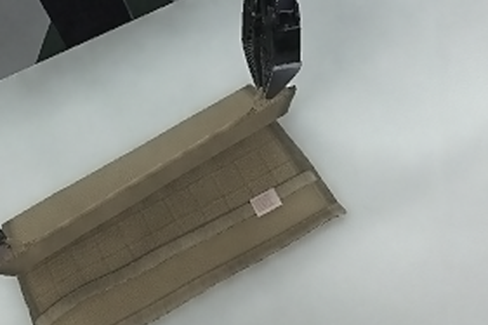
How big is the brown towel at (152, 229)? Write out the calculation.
Real size ~ 33.5 cm
Edge pixels: (25, 302), (298, 147)
Size in the image = sqrt((298 - 25)**2 + (302 - 147)**2) = 314 px
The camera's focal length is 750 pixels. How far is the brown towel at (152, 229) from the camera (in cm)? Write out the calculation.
Distance = focal length * real size / size in the image = 750 * 33.5 / 314 = 80.0 cm
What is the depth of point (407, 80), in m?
0.832
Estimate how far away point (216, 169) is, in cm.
82.5
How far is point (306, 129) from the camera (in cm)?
83.0
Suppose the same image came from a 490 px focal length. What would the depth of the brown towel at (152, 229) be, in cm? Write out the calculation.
Distance = focal length * real size / size in the image = 490 * 33.5 / 314 = 52.3 cm
